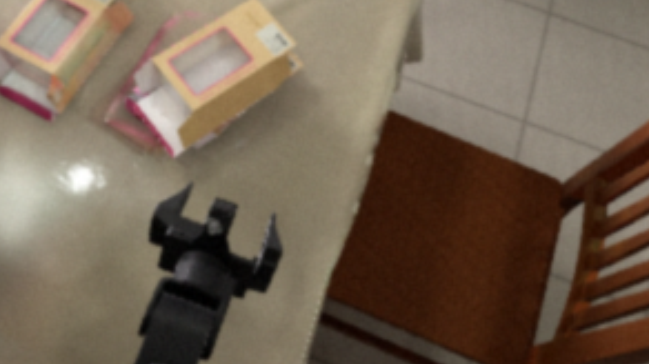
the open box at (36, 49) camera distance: 0.96 meters
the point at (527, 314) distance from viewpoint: 1.36 meters
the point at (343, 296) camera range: 1.31 meters
